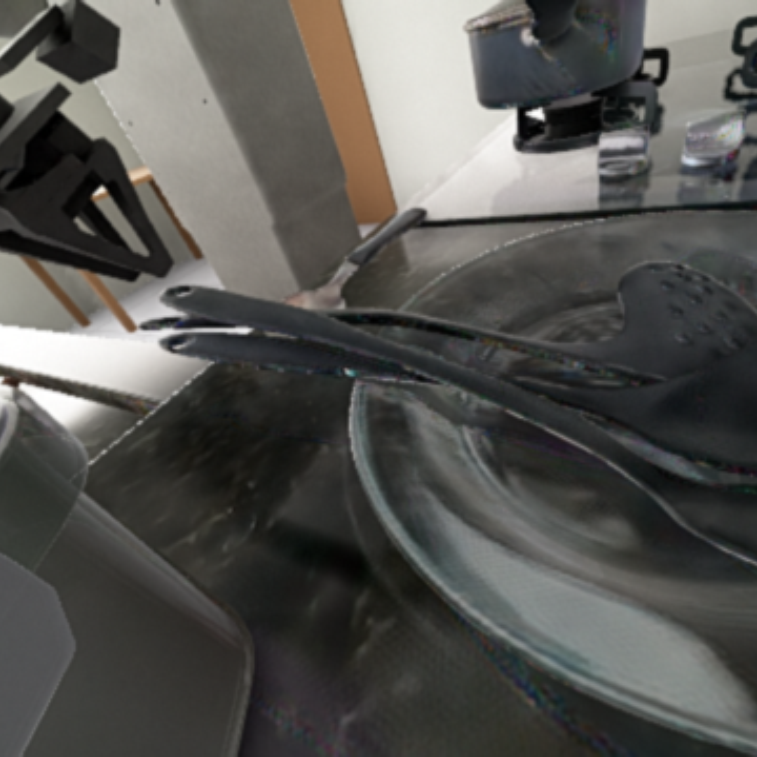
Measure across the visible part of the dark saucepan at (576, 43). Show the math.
True size ≈ 15.3 cm
Edges: (471, 64), (645, 30)
Size in the image = √((645 − 471)² + (64 − 30)²) = 177 px
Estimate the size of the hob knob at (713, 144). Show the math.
True size ≈ 3.4 cm
Edges: (713, 116), (713, 167)
Size in the image = 167 − 116 = 51 px
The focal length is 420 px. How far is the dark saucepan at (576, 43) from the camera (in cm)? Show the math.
Depth = focal length × true size ÷ size in the image = 420 × 15.3 ÷ 177 = 36.3 cm
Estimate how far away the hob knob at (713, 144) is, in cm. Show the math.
Depth = focal length × true size ÷ size in the image = 420 × 3.4 ÷ 51 = 28.0 cm
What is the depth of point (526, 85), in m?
0.371
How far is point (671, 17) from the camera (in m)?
0.967
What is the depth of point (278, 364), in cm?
16.0
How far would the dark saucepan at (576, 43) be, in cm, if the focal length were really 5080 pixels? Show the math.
Depth = focal length × true size ÷ size in the image = 5080 × 15.3 ÷ 177 = 439.1 cm
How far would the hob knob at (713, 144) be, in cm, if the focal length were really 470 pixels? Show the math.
Depth = focal length × true size ÷ size in the image = 470 × 3.4 ÷ 51 = 31.3 cm
